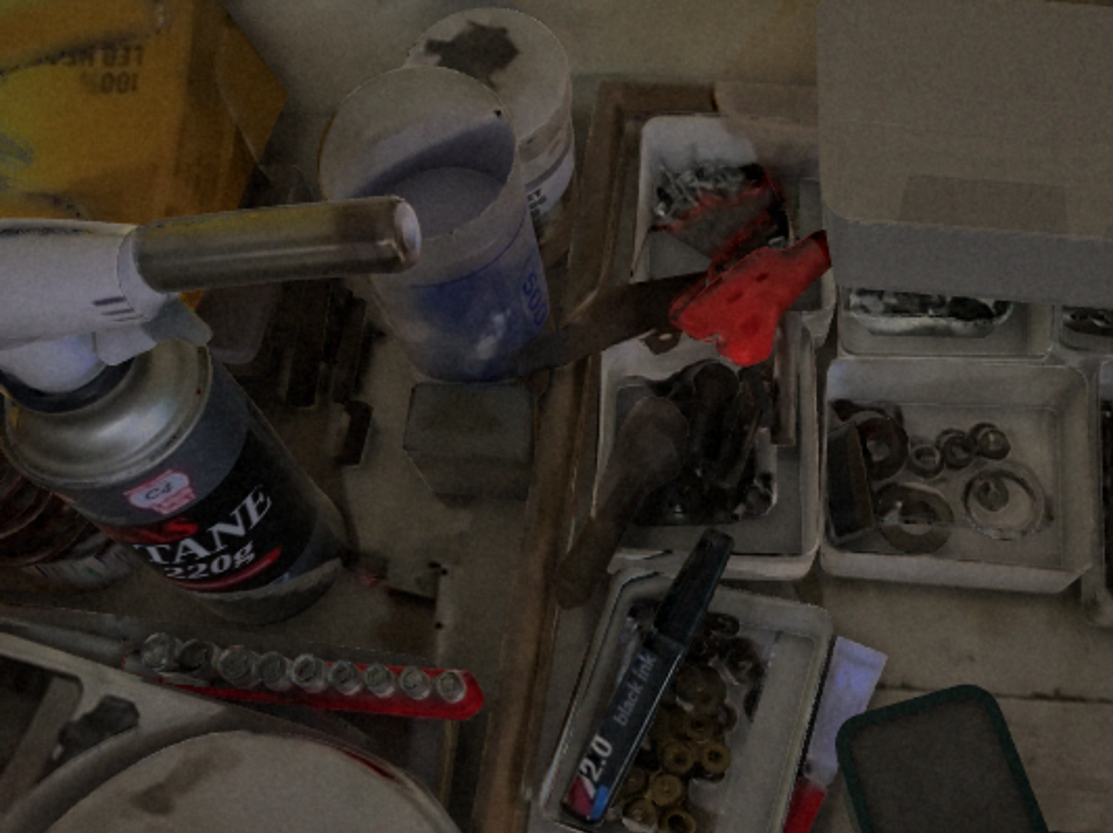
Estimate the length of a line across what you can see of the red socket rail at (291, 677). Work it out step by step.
True span ≈ 14.0 cm
Opposite edges: (123, 657), (486, 702)
Apparent span = √((486 − 123)² + (702 − 657)²) = 366 px
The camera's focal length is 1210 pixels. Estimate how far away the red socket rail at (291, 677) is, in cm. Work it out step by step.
Depth = focal length × true span / apparent span = 1210 × 14.0 / 366 = 46.3 cm
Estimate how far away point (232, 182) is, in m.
0.581
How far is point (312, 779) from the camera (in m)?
0.401
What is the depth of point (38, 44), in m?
0.540
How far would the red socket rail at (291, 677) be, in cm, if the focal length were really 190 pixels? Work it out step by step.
Depth = focal length × true span / apparent span = 190 × 14.0 / 366 = 7.3 cm
